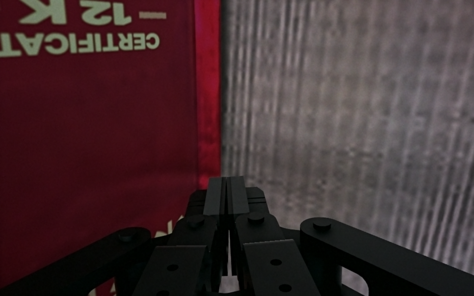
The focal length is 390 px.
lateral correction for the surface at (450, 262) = right
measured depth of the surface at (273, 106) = 19.5 centimetres
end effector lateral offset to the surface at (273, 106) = 2.3 centimetres to the right
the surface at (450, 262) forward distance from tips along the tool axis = 1.5 centimetres
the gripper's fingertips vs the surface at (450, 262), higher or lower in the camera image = higher
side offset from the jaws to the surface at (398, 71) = 7.3 centimetres to the right
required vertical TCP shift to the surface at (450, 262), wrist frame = 3.6 centimetres down
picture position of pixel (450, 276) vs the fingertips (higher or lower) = lower
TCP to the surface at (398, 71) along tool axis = 2.8 centimetres
